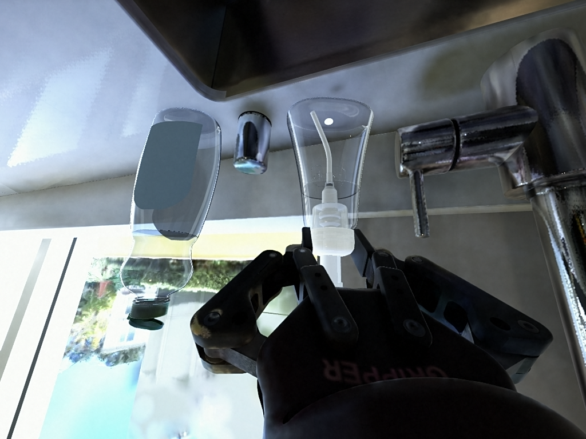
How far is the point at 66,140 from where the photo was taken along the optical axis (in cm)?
28.9

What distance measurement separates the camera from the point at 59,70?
184mm

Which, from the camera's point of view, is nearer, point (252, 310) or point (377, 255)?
point (252, 310)

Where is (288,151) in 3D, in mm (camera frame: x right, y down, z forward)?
(-7, -99, 287)

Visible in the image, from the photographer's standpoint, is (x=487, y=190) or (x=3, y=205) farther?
(x=3, y=205)

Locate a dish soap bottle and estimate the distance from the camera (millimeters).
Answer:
(171, 208), 188 millimeters

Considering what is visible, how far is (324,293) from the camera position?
82 mm

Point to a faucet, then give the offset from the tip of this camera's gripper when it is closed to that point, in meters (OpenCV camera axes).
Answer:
(527,110), offset (0.132, -0.092, -0.033)

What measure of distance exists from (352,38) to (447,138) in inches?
4.88

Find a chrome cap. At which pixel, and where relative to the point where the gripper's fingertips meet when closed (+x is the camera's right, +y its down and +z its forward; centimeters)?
[248, 148], offset (-7.9, -9.1, 4.0)

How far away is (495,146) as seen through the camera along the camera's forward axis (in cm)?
14.3

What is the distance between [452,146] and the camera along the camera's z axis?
0.495ft

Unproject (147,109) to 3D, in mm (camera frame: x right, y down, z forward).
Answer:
(-167, -127, 226)

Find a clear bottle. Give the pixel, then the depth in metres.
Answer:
[328,131], 0.161 metres

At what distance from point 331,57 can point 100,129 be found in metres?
0.30

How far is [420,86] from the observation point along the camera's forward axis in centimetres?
18.5

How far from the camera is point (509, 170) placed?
0.14m

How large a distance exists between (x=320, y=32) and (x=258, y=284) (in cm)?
24.1

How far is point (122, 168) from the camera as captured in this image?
365 millimetres

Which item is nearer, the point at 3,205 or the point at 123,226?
the point at 123,226
